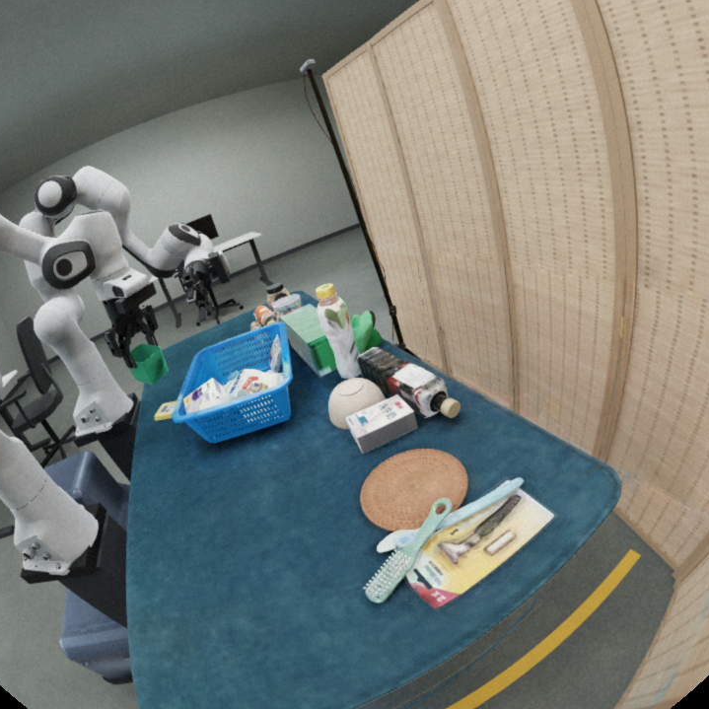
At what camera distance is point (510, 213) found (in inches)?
39.51

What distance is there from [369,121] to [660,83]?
4.323 feet

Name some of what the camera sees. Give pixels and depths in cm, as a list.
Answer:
- brown woven coaster (394, 497): 49.7 cm
- blue basket (206, 361): 93.0 cm
- white milk carton (392, 426): 59.3 cm
- yellow package (470, 555): 37.8 cm
- white bottle (336, 313): 72.9 cm

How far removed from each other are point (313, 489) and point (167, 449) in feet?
1.350

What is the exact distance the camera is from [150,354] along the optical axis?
75.2cm

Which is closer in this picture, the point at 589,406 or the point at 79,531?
the point at 79,531

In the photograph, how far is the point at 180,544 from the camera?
1.634 feet

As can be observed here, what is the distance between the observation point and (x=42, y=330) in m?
0.653

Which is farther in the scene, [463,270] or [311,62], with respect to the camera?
[463,270]

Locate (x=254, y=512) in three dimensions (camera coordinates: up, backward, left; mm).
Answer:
(-264, -540, 160)

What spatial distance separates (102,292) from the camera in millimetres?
575

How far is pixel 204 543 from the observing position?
495mm

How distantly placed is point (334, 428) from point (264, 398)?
14.5cm

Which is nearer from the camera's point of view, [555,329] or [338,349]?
[338,349]

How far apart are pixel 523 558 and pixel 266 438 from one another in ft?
1.702

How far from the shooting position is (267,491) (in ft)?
1.888

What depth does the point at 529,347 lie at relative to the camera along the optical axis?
1208 mm

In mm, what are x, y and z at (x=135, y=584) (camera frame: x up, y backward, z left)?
(-390, -428, 344)
